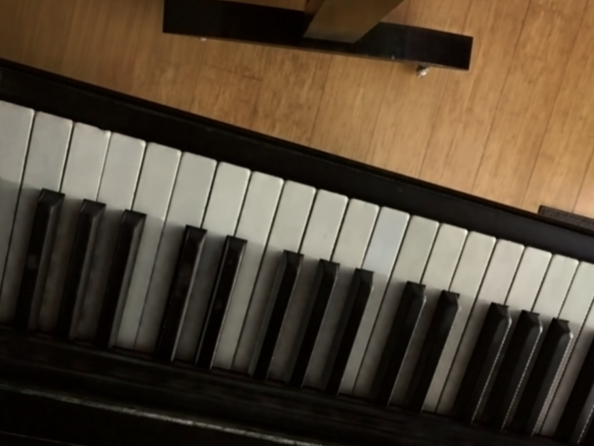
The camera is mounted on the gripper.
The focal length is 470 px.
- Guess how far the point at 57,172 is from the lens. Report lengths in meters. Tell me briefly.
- Its depth is about 0.308 m.
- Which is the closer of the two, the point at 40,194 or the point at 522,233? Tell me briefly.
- The closer one is the point at 40,194.
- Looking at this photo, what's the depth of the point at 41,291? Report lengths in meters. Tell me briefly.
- 0.317 m.
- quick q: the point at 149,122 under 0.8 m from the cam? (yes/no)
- Yes.
